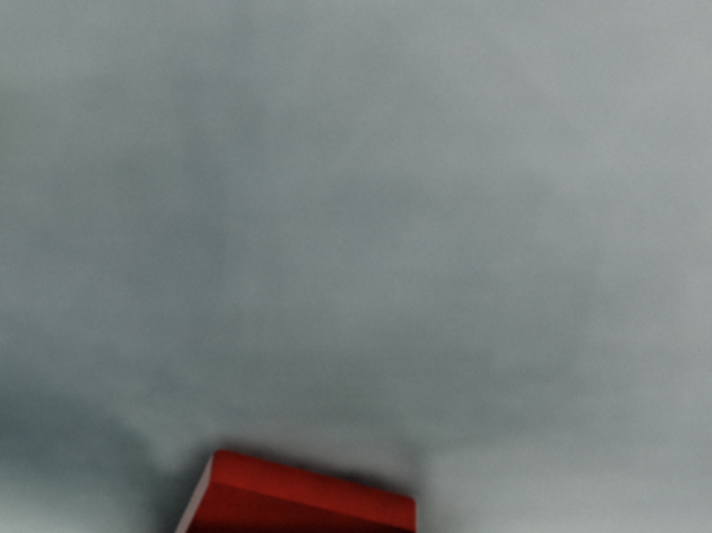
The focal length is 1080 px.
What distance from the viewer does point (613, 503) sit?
0.131 m

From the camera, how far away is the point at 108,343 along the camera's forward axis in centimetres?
11.5

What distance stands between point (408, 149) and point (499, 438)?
0.042 meters

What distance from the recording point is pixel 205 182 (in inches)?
3.96

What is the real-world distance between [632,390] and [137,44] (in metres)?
0.064

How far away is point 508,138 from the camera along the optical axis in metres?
0.097

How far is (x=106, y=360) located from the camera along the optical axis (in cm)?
11.6

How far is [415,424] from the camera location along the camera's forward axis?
12.3 cm

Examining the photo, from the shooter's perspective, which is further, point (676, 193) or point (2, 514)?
point (2, 514)

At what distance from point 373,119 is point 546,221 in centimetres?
2.0

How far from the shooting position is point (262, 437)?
124 mm

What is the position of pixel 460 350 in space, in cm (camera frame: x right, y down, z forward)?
(1.1, 0.9, 11.5)

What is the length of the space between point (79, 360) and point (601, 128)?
60 mm

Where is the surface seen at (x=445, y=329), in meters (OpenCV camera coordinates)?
(0.009, 0.007, 0.113)

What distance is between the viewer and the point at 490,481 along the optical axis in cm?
12.9

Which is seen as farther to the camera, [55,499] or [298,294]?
[55,499]

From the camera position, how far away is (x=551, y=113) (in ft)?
0.313

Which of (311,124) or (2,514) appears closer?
(311,124)

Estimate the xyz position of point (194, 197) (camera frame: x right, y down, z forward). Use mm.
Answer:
(-15, -6, 102)

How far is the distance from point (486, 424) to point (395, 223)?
0.031 meters

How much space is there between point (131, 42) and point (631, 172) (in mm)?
46
